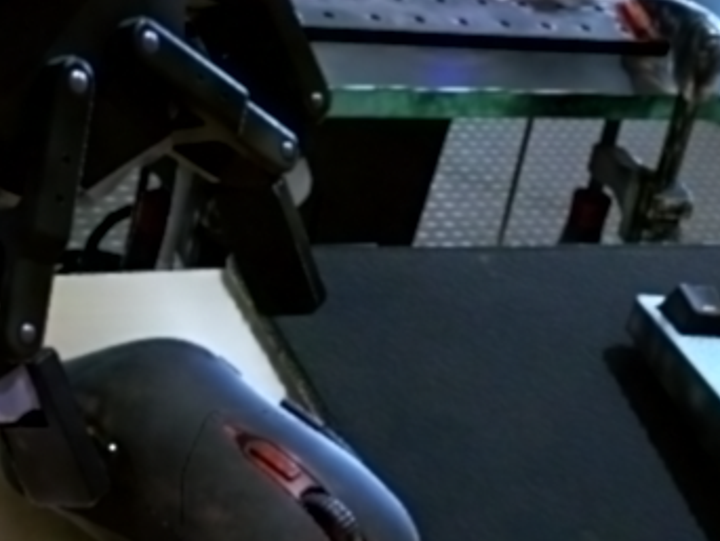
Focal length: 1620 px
<question>which is deeper the black computer mouse at x=165, y=424 or the surface at x=552, y=419
Answer in a sentence.</question>
<answer>In terms of distance to the camera, between the black computer mouse at x=165, y=424 and the surface at x=552, y=419 the larger belongs to the surface at x=552, y=419.</answer>
<question>Work out which of the surface at x=260, y=15 and the surface at x=664, y=329 is closer to the camera. Answer in a sentence.</question>
<answer>The surface at x=260, y=15 and the surface at x=664, y=329 differ in depth, and the closer of them is the surface at x=260, y=15.</answer>
<question>Please tell me the depth of the surface at x=335, y=291 as seen from the camera. Answer in a sentence.</question>
<answer>Along the camera's viewing axis, the surface at x=335, y=291 is 52.7 cm out.</answer>
<question>What's the spatial distance between the surface at x=552, y=419 and the black computer mouse at x=165, y=424? Answer in a sentence.</question>
<answer>The vector from the surface at x=552, y=419 to the black computer mouse at x=165, y=424 has a length of 14.6 cm.</answer>
<question>Report the depth value at the surface at x=251, y=57. Answer in a sentence.</question>
<answer>The estimated depth of the surface at x=251, y=57 from the camera is 44.0 cm.</answer>
<question>Of the two, the surface at x=249, y=11 and the surface at x=689, y=325, which is closest to the camera? Answer in a sentence.</question>
<answer>Of the surface at x=249, y=11 and the surface at x=689, y=325, the lower depth value goes to the surface at x=249, y=11.</answer>
